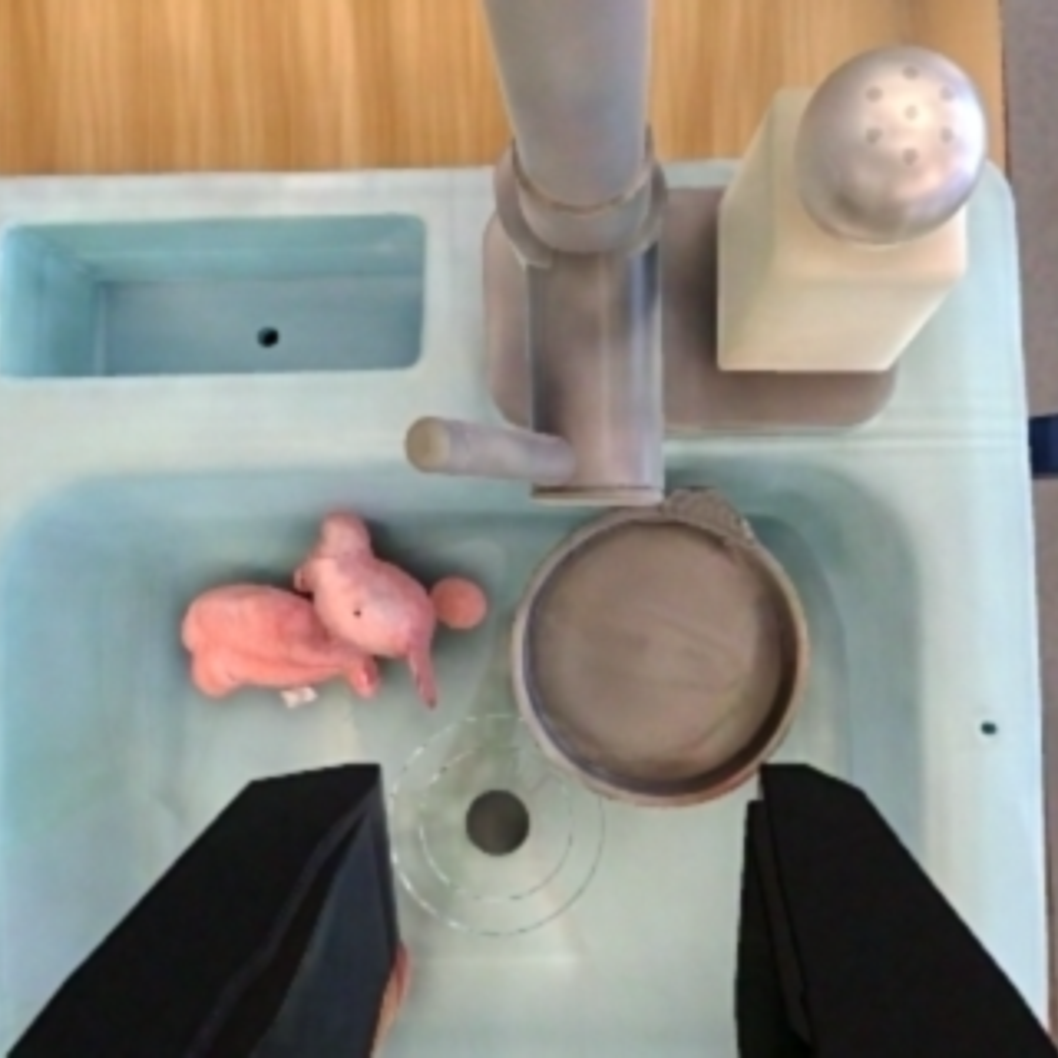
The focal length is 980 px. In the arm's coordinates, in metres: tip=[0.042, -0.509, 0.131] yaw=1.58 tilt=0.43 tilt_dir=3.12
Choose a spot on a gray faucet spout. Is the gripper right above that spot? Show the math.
Gray faucet spout: at (560, 94)
Where the gripper would land: (584, 713)
Offset right in the image ≈ 0.000 m
Offset up in the image ≈ 0.088 m
Image right, in the arm's axes = (cos(yaw), sin(yaw)) = (cos(1.58), sin(1.58)) = (-0.009, 1.000)
Image up, in the arm's axes = (-sin(yaw), cos(yaw)) = (-1.000, -0.009)
Move = offset right · image right + offset up · image up = 0.000 · (-0.009, 1.000) + 0.088 · (-1.000, -0.009) = (-0.088, -0.001) m
New position = tip + move = (0.042, -0.509) + (-0.088, -0.001) = (-0.046, -0.510) m
Distance to move = √((-0.088)² + (-0.001)²) = 0.088 m
Lined up (within 0.02 m)? 0.088 ≥ 0.02, so no
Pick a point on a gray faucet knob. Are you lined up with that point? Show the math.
Gray faucet knob: at (510, 457)
Where the gripper would land: (584, 713)
Offset right in the image ≈ -0.010 m
Offset up in the image ≈ 0.050 m
Image right, in the arm's axes = (cos(yaw), sin(yaw)) = (cos(1.58), sin(1.58)) = (-0.009, 1.000)
Image up, in the arm's axes = (-sin(yaw), cos(yaw)) = (-1.000, -0.009)
Move = offset right · image right + offset up · image up = -0.010 · (-0.009, 1.000) + 0.050 · (-1.000, -0.009) = (-0.050, -0.010) m
New position = tip + move = (0.042, -0.509) + (-0.050, -0.010) = (-0.008, -0.519) m
Distance to move = √((-0.050)² + (-0.010)²) = 0.051 m
Lined up (within 0.02 m)? 0.051 ≥ 0.02, so no
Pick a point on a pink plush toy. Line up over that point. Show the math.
Pink plush toy: at (262, 646)
Where the gripper would land: (584, 713)
Offset right in the image ≈ -0.084 m
Offset up in the image ≈ 0.013 m
Image right, in the arm's axes = (cos(yaw), sin(yaw)) = (cos(1.58), sin(1.58)) = (-0.009, 1.000)
Image up, in the arm's axes = (-sin(yaw), cos(yaw)) = (-1.000, -0.009)
Move = offset right · image right + offset up · image up = -0.084 · (-0.009, 1.000) + 0.013 · (-1.000, -0.009) = (-0.012, -0.084) m
New position = tip + move = (0.042, -0.509) + (-0.012, -0.084) = (0.030, -0.593) m
Distance to move = √((-0.012)² + (-0.084)²) = 0.085 m
Lined up before moving (within 0.02 m)? 0.085 ≥ 0.02, so no
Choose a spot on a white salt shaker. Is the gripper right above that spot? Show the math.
White salt shaker: at (821, 236)
Where the gripper would land: (584, 713)
Offset right in the image ≈ 0.038 m
Offset up in the image ≈ 0.083 m
Image right, in the arm's axes = (cos(yaw), sin(yaw)) = (cos(1.58), sin(1.58)) = (-0.009, 1.000)
Image up, in the arm's axes = (-sin(yaw), cos(yaw)) = (-1.000, -0.009)
Move = offset right · image right + offset up · image up = 0.038 · (-0.009, 1.000) + 0.083 · (-1.000, -0.009) = (-0.083, 0.037) m
New position = tip + move = (0.042, -0.509) + (-0.083, 0.037) = (-0.041, -0.472) m
Distance to move = √((-0.083)² + 0.037²) = 0.091 m
Lined up (within 0.02 m)? 0.091 ≥ 0.02, so no
